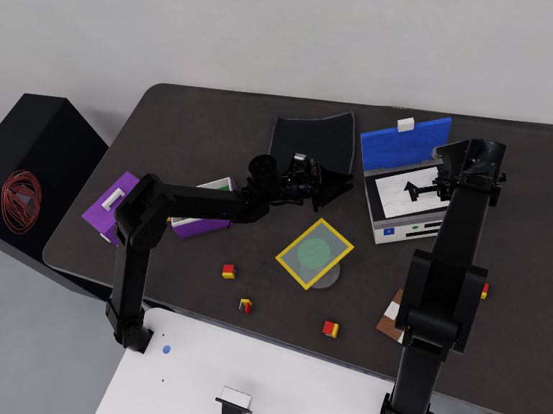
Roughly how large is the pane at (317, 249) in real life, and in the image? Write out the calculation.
True span ≈ 13.9 cm
Edge pixels: (290, 273), (337, 232)
Span in pixels = √((337 − 290)² + (273 − 232)²) = 62 px
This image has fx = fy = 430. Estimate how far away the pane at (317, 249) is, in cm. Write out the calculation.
Depth = focal length × true span ÷ span in pixels = 430 × 13.9 ÷ 62 = 96.4 cm
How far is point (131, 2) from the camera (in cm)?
126.2
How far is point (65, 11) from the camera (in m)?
1.398
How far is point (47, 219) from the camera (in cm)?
161.3
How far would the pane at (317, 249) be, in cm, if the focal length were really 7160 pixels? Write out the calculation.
Depth = focal length × true span ÷ span in pixels = 7160 × 13.9 ÷ 62 = 1605.2 cm
